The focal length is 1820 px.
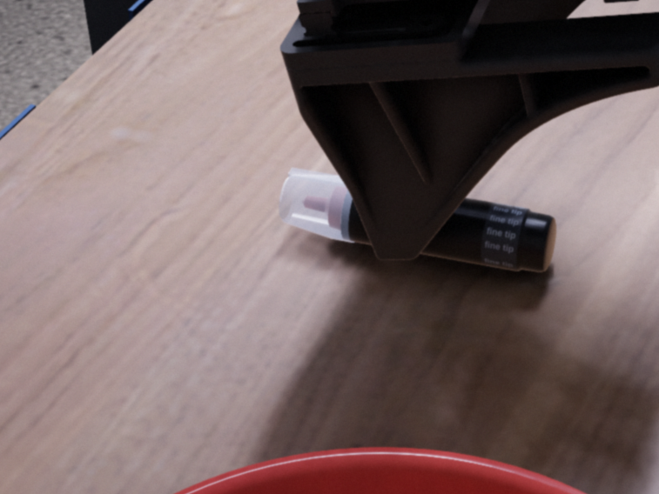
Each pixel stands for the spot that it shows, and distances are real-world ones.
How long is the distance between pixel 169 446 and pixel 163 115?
162 mm

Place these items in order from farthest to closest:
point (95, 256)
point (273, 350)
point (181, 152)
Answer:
point (181, 152), point (95, 256), point (273, 350)

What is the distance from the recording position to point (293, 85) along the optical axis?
0.48 meters

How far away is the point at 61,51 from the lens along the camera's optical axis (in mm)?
2266

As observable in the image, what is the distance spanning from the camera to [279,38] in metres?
0.66

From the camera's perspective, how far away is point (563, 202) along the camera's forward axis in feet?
1.90

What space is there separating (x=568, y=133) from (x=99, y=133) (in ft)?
0.52

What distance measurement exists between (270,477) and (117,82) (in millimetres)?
262

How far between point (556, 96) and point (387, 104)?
45mm

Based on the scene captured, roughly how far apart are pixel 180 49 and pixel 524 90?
226 mm

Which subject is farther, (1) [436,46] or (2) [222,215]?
(2) [222,215]

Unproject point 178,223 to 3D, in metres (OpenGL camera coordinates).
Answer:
(-0.048, 0.007, -0.581)

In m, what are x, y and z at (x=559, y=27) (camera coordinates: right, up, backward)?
(0.058, 0.056, -0.459)

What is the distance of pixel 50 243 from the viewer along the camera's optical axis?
0.58 m

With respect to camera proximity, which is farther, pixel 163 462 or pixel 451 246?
pixel 451 246

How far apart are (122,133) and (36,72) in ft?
5.40

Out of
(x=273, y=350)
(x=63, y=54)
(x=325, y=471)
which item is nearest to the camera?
(x=325, y=471)

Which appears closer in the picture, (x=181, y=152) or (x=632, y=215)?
(x=632, y=215)

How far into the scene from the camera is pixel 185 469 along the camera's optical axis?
496mm

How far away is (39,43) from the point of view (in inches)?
89.90

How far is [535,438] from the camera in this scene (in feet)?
1.63

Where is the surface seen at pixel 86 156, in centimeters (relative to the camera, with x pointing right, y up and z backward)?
(-8.2, 3.1, -61.3)

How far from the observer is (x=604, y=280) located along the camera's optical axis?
547 millimetres
